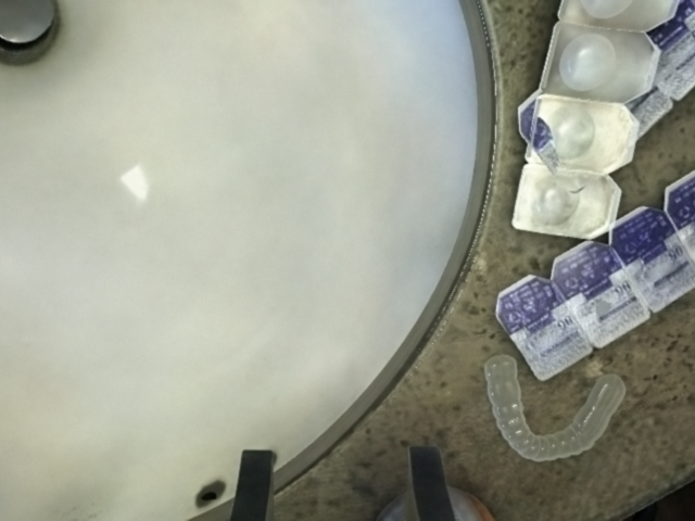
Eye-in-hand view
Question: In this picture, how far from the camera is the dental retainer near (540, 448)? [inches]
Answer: 11.4 in

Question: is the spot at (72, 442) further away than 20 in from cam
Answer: no

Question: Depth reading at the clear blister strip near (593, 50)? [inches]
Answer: 9.9 in

